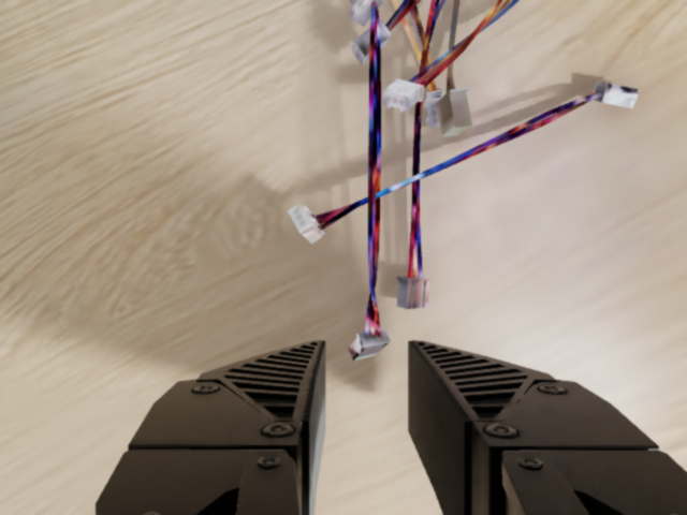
**The wire connector seen at 452,103 and pixel 433,396: which is further from the camera?
[1] the wire connector seen at 452,103
[2] pixel 433,396**
[1]

**Pixel 373,255 and pixel 494,380: which is further from the camera?
[1] pixel 373,255
[2] pixel 494,380**
[1]

**Estimate the real-world distance between pixel 532,452 and pixel 242,415.
[1] 2.3 cm
[2] 4.5 cm
[3] 18.1 cm
[4] 9.0 cm**
[2]

**i need the depth for pixel 532,452
[1] 3.0 cm
[2] 6.4 cm**
[2]

**Can you tell how far pixel 573,433 is from the camera?
[1] 7.1 cm
[2] 4.3 cm
[3] 11.5 cm**
[1]

